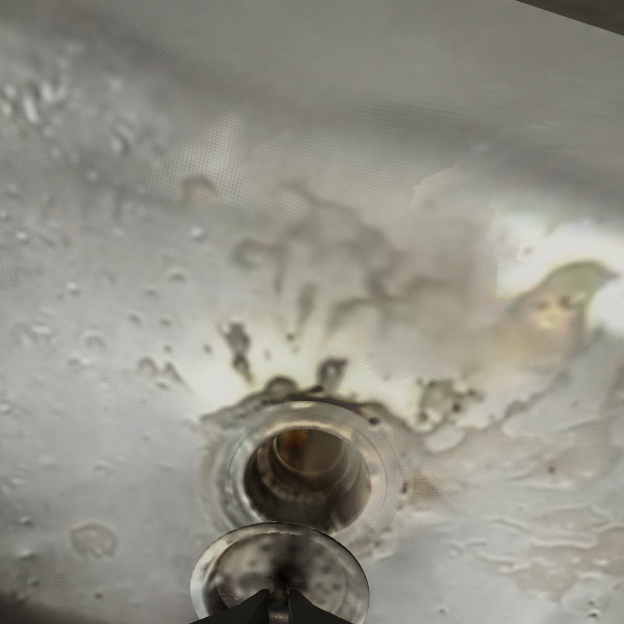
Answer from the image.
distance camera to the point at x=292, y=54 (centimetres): 13.1
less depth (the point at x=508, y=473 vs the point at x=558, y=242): point at x=558, y=242
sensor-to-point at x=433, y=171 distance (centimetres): 17.0
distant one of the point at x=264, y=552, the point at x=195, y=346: point at x=195, y=346
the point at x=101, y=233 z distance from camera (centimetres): 19.3
